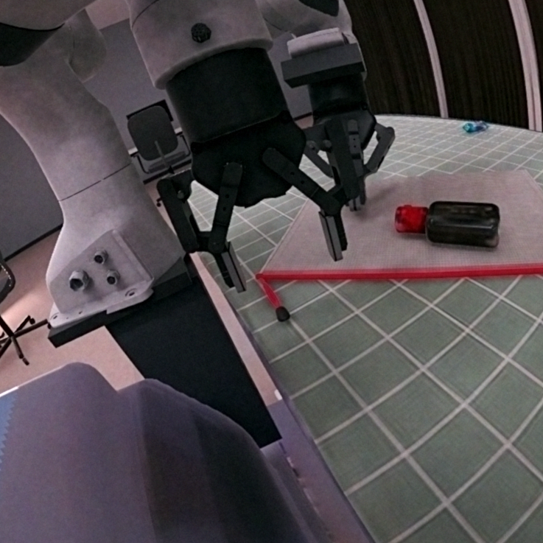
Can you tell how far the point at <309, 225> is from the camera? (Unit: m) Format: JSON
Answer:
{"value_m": 0.399}
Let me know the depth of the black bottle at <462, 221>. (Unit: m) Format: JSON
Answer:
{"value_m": 0.257}
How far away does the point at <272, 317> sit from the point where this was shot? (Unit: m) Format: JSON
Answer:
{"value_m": 0.281}
